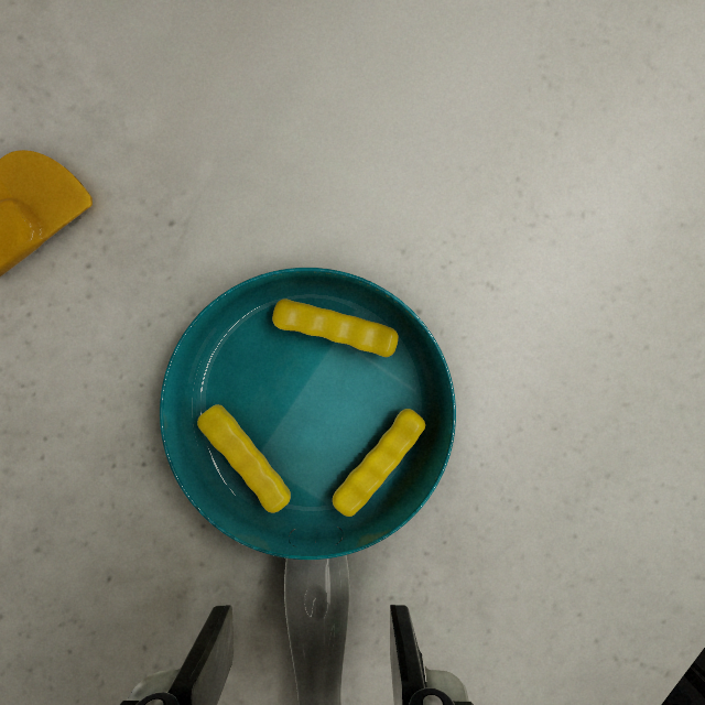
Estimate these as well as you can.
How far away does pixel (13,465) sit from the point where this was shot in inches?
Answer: Around 7 in
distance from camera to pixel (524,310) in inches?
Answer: Around 7 in
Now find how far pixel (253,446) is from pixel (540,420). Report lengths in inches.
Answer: Around 5 in
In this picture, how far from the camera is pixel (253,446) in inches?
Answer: Around 7 in
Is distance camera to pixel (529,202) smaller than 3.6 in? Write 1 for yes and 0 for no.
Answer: 0
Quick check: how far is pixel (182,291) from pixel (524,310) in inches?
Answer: Around 6 in
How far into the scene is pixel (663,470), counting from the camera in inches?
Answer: Around 8 in
